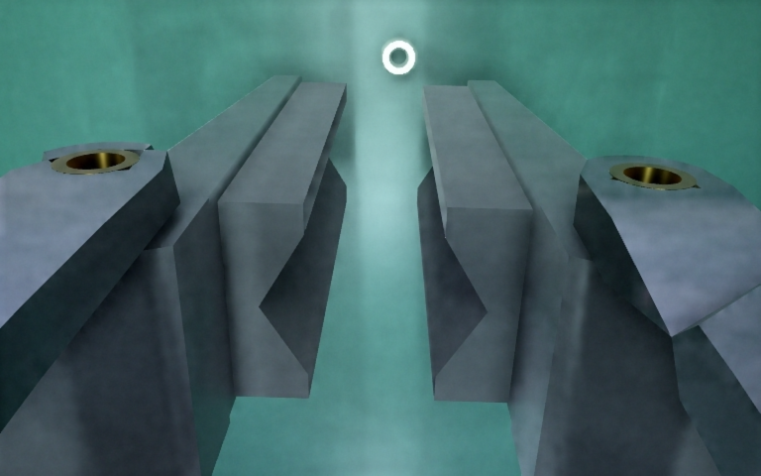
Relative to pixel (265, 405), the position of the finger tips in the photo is higher.
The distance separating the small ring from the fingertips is 16 mm.
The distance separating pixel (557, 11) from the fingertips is 39 mm.
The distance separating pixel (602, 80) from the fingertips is 43 mm.
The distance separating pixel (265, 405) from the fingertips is 73 mm.
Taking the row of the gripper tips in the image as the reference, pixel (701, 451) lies below it.
